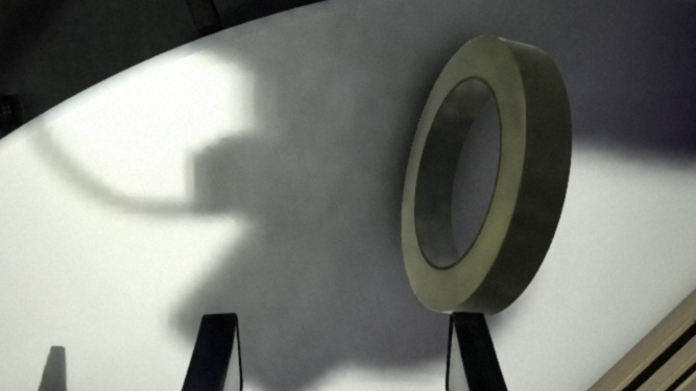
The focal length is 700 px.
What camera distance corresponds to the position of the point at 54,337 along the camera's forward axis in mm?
339

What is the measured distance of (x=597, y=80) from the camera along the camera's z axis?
0.348 metres

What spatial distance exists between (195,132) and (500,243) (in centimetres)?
15.2

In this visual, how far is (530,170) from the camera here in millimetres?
235

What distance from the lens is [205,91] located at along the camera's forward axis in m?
0.313

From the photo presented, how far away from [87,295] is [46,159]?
0.230ft

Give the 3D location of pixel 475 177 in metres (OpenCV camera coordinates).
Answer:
(0.064, -0.009, 0.353)

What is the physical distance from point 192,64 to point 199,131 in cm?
3.1

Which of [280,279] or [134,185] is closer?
[134,185]

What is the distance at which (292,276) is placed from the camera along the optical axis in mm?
353

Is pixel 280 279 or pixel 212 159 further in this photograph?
pixel 280 279

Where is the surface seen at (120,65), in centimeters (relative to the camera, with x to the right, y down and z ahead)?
(-43.3, -24.8, 132.4)

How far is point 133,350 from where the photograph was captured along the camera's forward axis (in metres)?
0.350

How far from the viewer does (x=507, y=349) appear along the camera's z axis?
393 mm

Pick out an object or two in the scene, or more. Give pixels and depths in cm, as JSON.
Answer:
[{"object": "cream tape roll", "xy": [487, 285], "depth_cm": 24.9}]

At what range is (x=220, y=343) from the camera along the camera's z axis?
5.39 inches

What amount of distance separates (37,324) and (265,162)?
5.36 inches

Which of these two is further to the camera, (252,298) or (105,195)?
(252,298)
